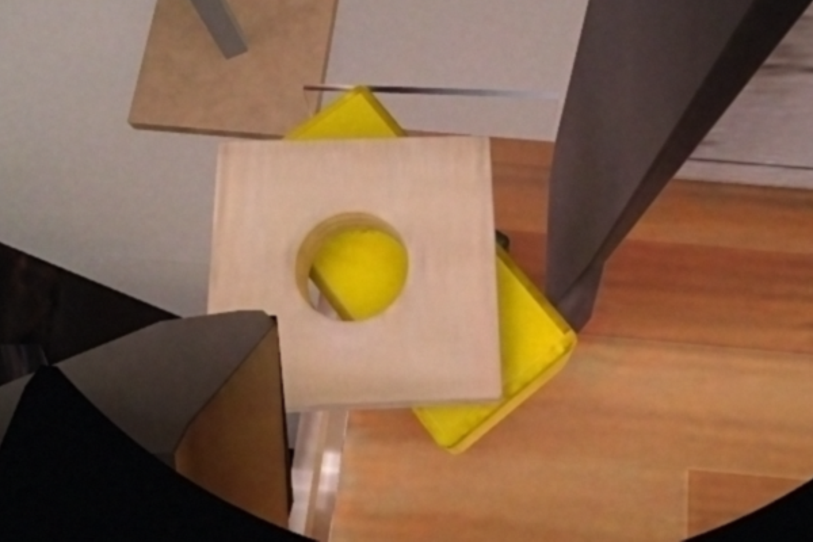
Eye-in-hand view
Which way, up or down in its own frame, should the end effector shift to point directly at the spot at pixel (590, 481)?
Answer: Down
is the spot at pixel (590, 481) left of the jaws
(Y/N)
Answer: N
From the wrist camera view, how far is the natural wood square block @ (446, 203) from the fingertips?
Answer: 5.4 cm
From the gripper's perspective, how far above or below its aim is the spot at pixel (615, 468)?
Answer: Down 6.8 cm
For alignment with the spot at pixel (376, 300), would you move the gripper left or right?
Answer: Left
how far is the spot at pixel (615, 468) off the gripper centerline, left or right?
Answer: Right 2.3 cm
